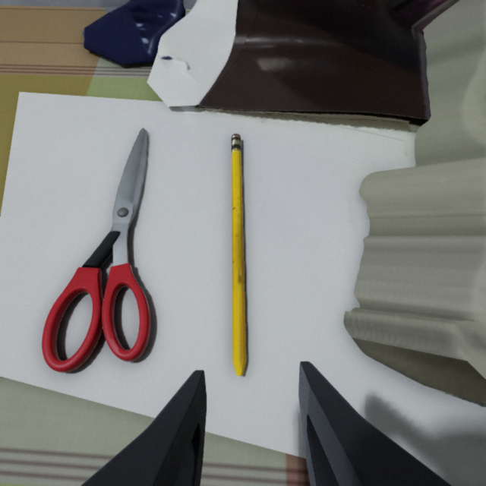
### Find the offset of the white curved paper @ 203,47 from the fingertip point, expressed in the gripper frame. (in cm)
Left 4.1 cm, then up 12.5 cm, then forward 26.2 cm.

### For a student exercise: find the displacement, in the gripper frame, from the fingertips to point 60,485. (in cm)
Left 9.6 cm, then down 9.8 cm, then forward 2.9 cm.

### If the hand keeps moving straight where it points, how far until the fingertips are level with point 90,200 in cm?
16.2 cm.

### Relative to the hand, does the red-handled scissors @ 125,276 fall on the left or right?
Left.

### Operator question: how far should I jog the arm left/right and up/down to center on point 410,424 in cm?
Right 8.5 cm, then down 7.6 cm.

### How far forward must the end effector still travel before its fingertips draw even with the yellow pencil @ 238,307 in cm?
9.2 cm.

